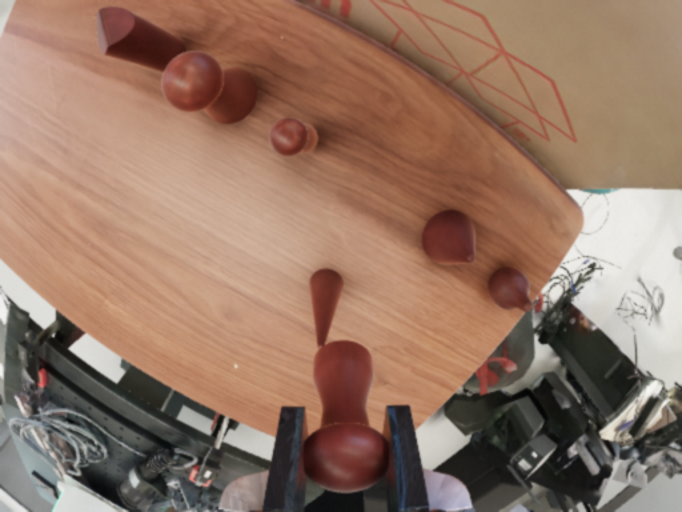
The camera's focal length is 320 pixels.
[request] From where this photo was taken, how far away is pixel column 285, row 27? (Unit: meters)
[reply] 0.168 m.
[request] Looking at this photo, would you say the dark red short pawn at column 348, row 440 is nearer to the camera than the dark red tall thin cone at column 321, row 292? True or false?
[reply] True.
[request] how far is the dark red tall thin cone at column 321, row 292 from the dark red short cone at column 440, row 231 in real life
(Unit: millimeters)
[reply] 85 mm.
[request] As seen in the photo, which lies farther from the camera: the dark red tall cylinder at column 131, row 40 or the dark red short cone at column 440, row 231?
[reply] The dark red short cone.
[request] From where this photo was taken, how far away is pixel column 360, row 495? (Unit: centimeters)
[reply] 75.4 cm.
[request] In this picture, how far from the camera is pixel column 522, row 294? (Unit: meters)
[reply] 0.198 m.
